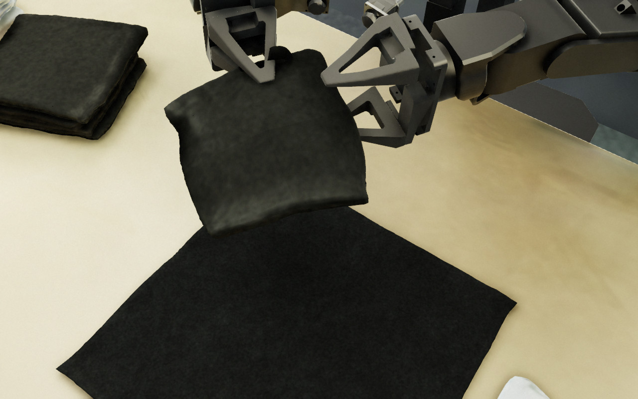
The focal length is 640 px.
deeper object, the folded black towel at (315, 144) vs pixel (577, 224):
pixel (577, 224)
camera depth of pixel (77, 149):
75 centimetres
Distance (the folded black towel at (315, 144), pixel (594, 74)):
31 centimetres
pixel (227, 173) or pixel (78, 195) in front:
pixel (227, 173)
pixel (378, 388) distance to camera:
57 centimetres
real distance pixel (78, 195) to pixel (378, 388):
39 centimetres
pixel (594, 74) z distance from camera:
65 centimetres
